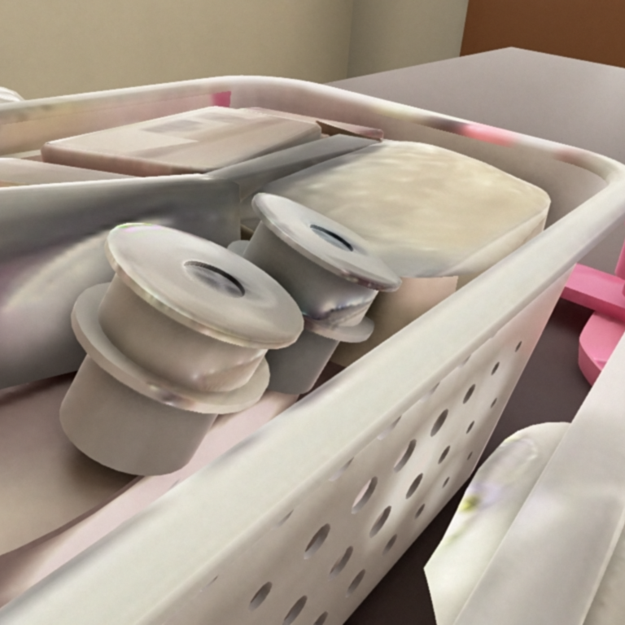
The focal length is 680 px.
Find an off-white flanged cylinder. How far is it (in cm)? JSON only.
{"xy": [206, 357], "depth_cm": 12.5}
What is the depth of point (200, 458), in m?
0.16
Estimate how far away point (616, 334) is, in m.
0.36
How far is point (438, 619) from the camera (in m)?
0.08
